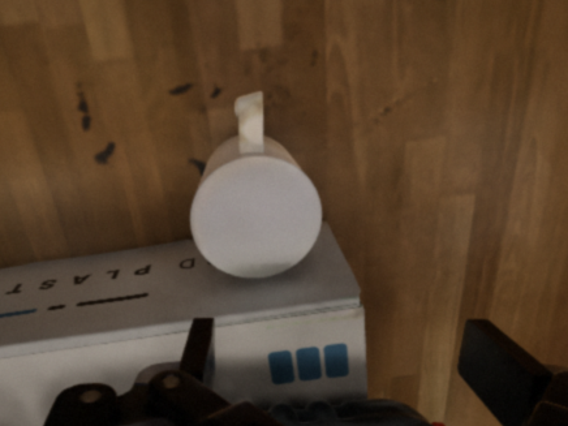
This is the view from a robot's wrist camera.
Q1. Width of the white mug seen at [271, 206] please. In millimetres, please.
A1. 65 millimetres

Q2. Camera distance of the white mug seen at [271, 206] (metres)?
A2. 0.242 metres

